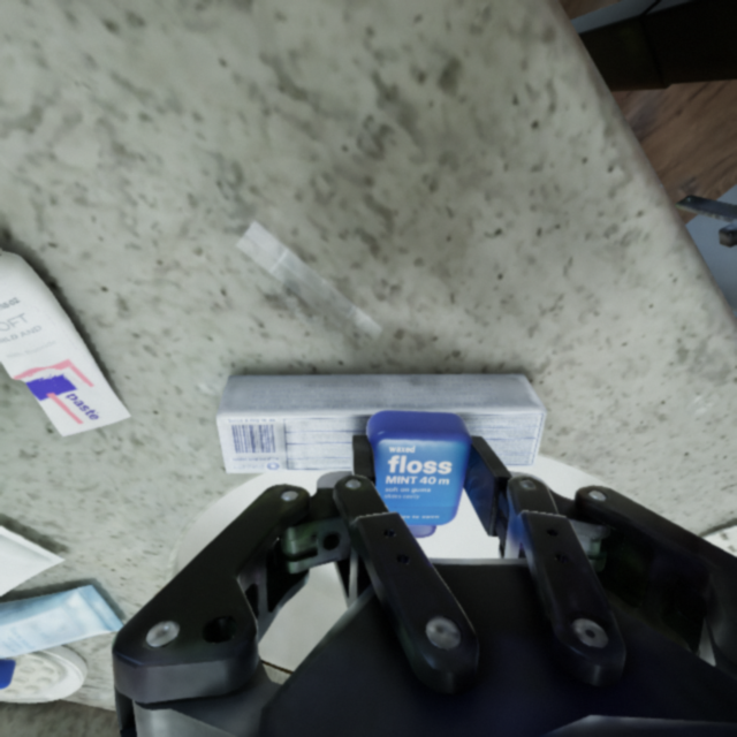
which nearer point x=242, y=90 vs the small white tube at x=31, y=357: Point x=242, y=90
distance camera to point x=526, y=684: 6.7 centimeters
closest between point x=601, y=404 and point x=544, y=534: Point x=544, y=534
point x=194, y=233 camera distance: 15.8 centimeters
